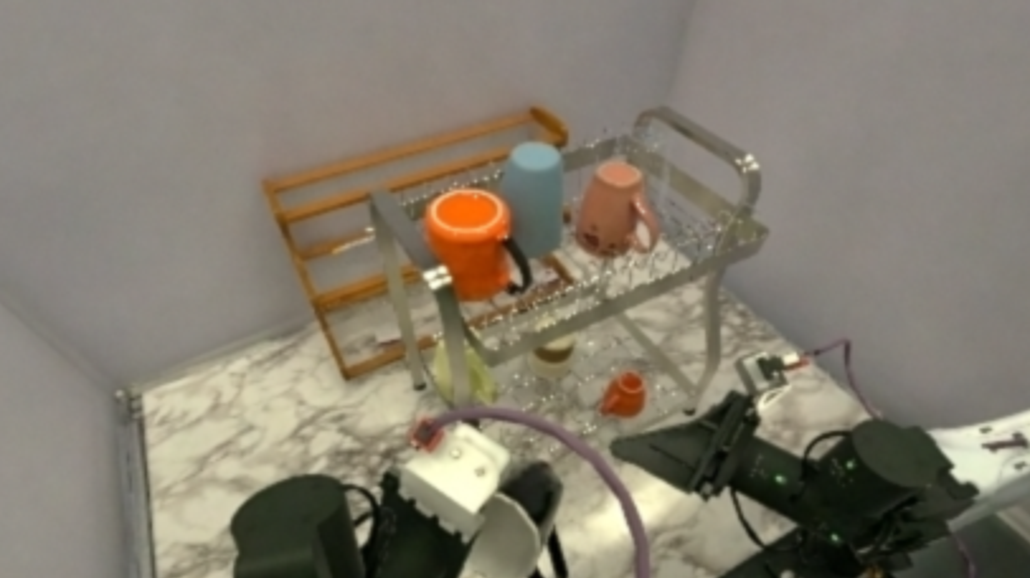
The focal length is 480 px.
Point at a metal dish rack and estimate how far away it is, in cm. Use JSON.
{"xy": [397, 216], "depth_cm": 47.9}
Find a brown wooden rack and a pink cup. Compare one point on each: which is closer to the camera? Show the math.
Brown wooden rack: at (364, 305), depth: about 95.5 cm
Pink cup: at (615, 231), depth: about 52.0 cm
Compare the depths: 52.0 < 95.5
Closer to the camera: pink cup
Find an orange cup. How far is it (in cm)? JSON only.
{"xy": [473, 259], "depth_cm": 46.4}
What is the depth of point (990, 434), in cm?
41.6
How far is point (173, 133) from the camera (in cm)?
64.5
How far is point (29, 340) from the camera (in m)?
0.721
